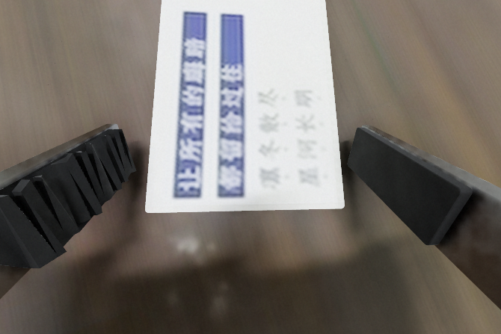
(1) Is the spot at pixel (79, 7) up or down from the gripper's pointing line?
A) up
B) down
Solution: A
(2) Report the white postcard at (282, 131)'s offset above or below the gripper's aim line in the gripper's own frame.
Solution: 0.002m up
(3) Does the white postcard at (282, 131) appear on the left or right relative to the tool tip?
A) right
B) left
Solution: A
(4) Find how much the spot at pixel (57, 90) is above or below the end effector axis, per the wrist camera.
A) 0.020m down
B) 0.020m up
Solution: B
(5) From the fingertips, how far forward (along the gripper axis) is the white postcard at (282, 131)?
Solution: 0.015m
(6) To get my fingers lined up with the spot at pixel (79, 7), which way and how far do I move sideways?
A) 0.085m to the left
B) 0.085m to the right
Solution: A
